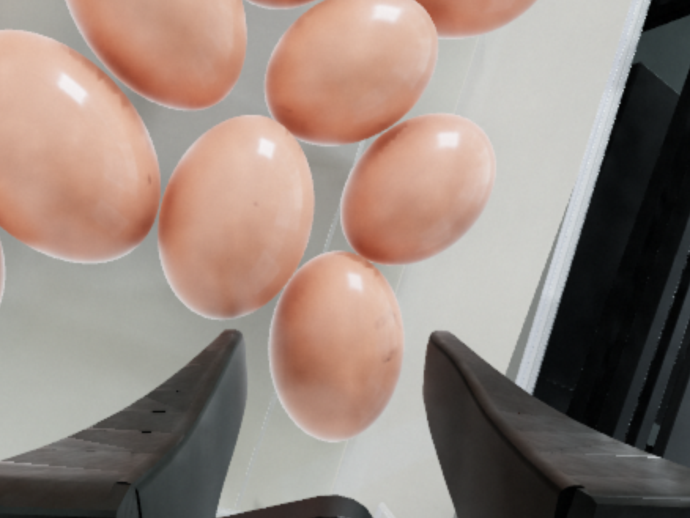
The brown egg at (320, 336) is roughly 4 cm across.
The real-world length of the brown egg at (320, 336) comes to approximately 5 cm.
